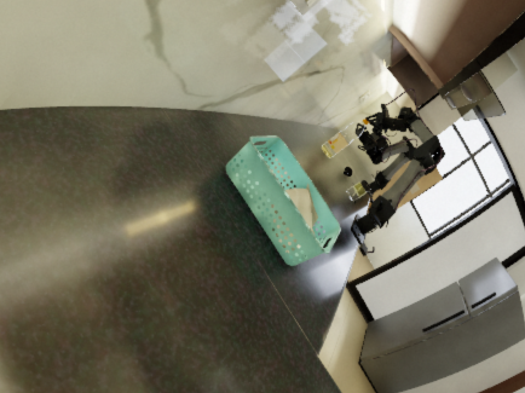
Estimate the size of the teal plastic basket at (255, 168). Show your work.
Actual span ≈ 24.6 cm
Edge pixels: (246, 142), (320, 255)
Span in pixels = √((320 - 246)² + (255 - 142)²) = 135 px
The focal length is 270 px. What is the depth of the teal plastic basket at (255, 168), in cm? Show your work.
Depth = focal length × actual span / span in pixels = 270 × 24.6 / 135 = 49.2 cm
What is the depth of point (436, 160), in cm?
80.6
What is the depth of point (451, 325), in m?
1.50
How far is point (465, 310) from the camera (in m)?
1.49
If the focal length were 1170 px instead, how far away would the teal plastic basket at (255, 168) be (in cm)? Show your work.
Depth = focal length × actual span / span in pixels = 1170 × 24.6 / 135 = 213.2 cm
